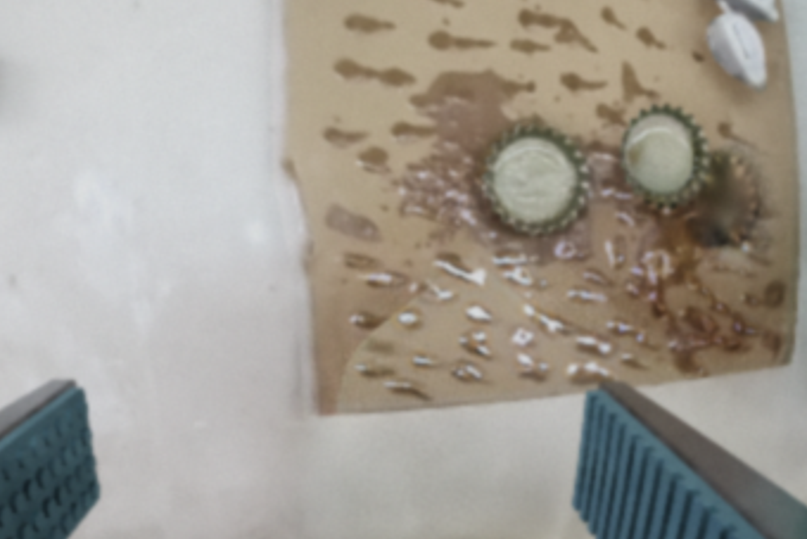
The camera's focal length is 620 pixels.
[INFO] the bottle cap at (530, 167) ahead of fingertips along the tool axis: 6.2 centimeters
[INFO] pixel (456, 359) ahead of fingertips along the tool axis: 6.7 centimeters
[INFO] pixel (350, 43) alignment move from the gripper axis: 0.1 centimeters to the right, 8.5 centimeters up
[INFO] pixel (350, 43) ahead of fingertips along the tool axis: 6.5 centimeters
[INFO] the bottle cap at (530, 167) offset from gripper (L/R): 5.2 centimeters to the right
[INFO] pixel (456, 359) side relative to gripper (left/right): Right
